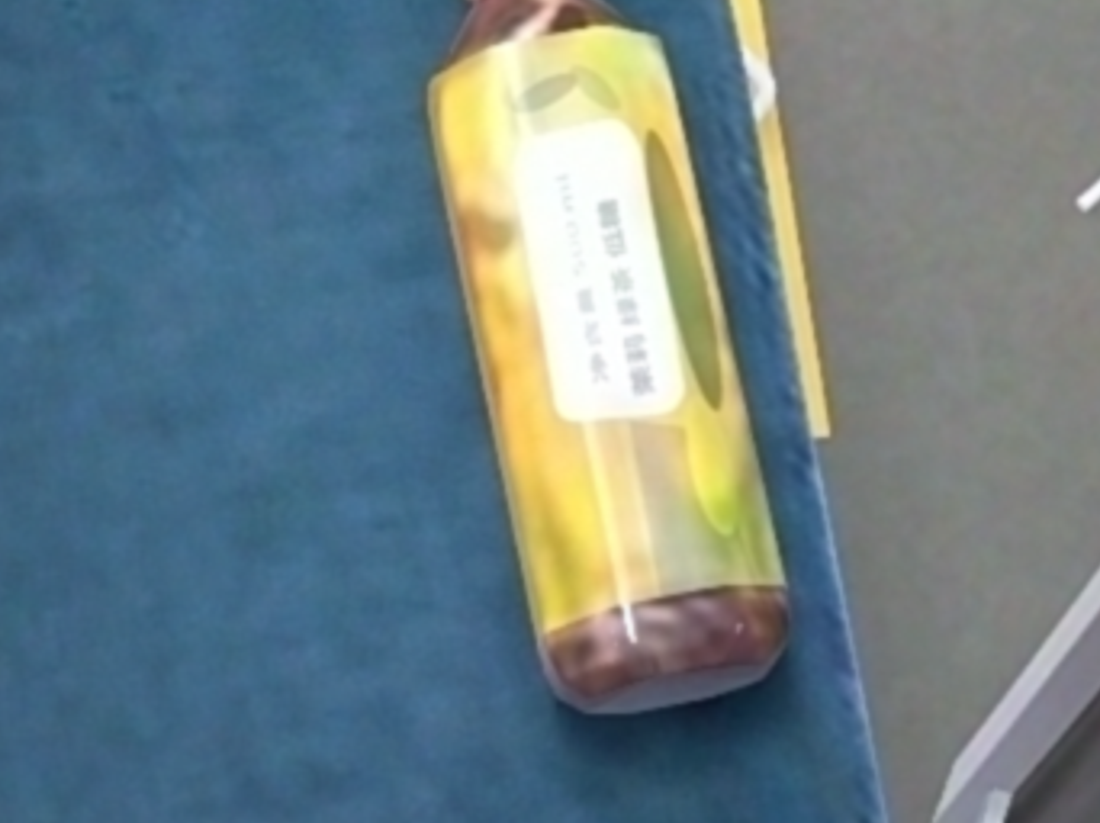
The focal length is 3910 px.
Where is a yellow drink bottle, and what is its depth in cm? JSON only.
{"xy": [596, 339], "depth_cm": 94.0}
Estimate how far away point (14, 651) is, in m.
0.980
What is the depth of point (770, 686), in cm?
98.0
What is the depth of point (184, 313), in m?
1.004
